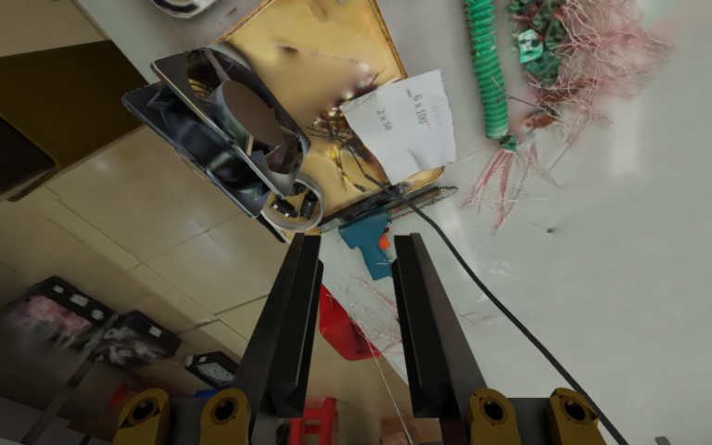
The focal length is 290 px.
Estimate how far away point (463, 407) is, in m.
0.070
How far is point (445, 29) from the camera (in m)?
0.307
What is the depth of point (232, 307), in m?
1.884
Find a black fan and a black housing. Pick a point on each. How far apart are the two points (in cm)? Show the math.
Black fan: pixel (235, 135), depth ~ 22.8 cm
Black housing: pixel (286, 207), depth ~ 36.9 cm
Difference across the image ~ 4.9 cm
Depth difference = 36.9 - 22.8 = 14.1 cm
Total distance = sqrt(difference across the image**2 + depth difference**2) = sqrt(4.9**2 + 14.1**2) = 14.9 cm
